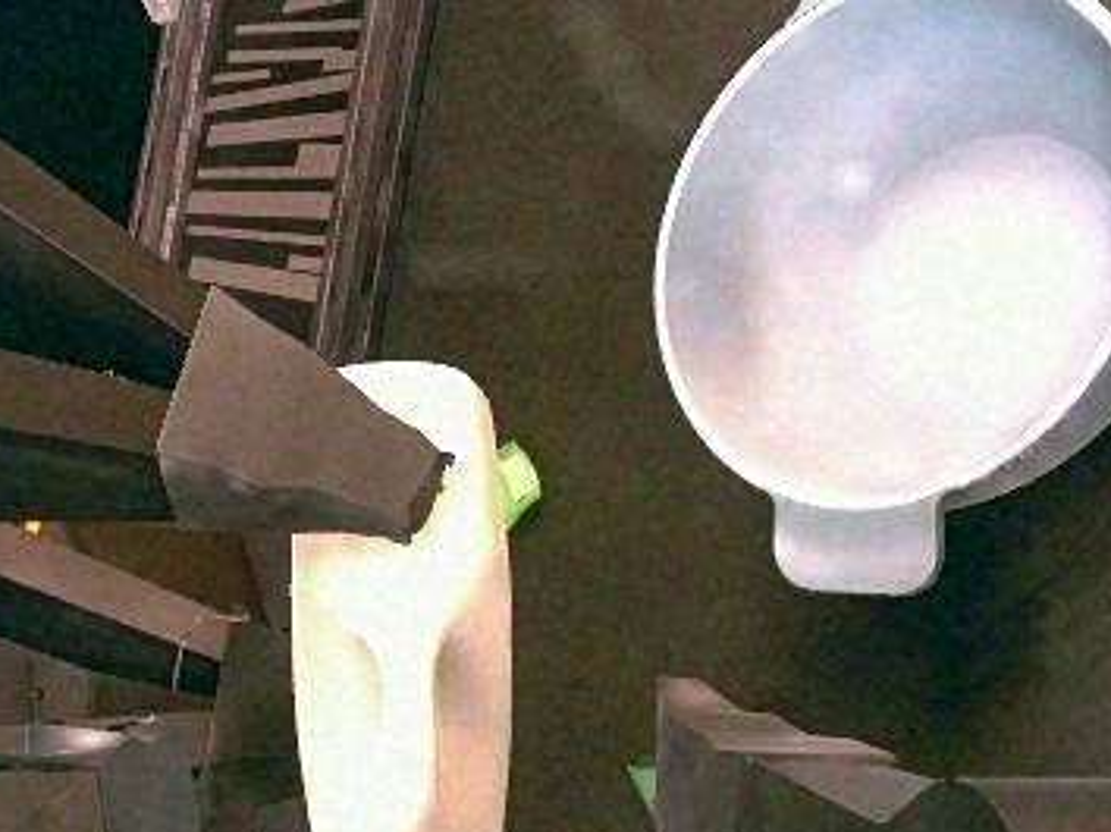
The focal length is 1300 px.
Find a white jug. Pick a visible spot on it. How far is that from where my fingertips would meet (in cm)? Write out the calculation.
Where the fingertips would meet: at (430, 758), depth ≈ 15.2 cm
White jug: at (362, 626), depth ≈ 13.7 cm
Ahead = object depth − fingertip depth = 13.7 − 15.2 = -1.5 cm
Right of the fingertips ≈ -0.7 cm
Down from the fingertips ≈ -1.7 cm
Total distance = √(ahead² + right² + down²) = √((-1.5)² + (-0.7)² + (-1.7)²) = 2.4 cm
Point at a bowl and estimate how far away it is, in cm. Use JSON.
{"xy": [1018, 243], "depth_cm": 31.0}
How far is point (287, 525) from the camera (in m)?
0.138
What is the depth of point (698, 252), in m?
0.336
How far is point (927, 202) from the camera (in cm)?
32.9
